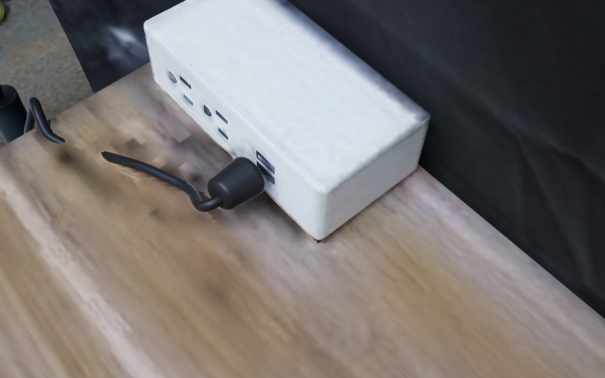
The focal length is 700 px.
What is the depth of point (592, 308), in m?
0.333
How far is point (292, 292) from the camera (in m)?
0.329
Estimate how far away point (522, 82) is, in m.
0.269
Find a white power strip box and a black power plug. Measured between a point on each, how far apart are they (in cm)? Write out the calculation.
White power strip box: at (255, 60), depth: about 34.6 cm
Black power plug: at (243, 171), depth: about 32.4 cm
Gap in the image plane: about 5.5 cm
Depth gap = 34.6 - 32.4 = 2.2 cm
Total distance = sqrt(gap in the image plane^2 + depth gap^2) = sqrt(5.5^2 + 2.2^2) = 5.9 cm
